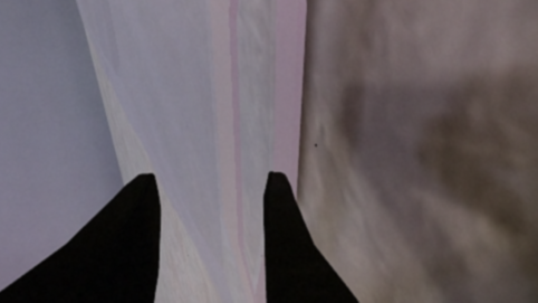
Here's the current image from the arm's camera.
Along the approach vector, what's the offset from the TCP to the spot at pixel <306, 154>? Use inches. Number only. 1.3
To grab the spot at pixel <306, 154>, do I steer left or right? right
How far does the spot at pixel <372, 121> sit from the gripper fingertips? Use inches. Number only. 1.7
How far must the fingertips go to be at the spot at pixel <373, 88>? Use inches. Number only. 1.8
